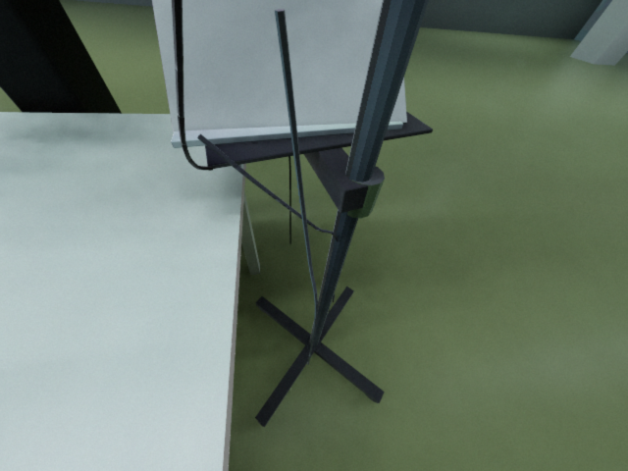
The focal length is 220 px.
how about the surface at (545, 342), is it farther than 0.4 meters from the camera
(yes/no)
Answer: yes
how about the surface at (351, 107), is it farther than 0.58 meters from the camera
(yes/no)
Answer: no
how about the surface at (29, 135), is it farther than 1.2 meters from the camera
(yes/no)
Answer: no
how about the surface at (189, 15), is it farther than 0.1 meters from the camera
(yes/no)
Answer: yes
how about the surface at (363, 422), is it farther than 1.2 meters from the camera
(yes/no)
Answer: no
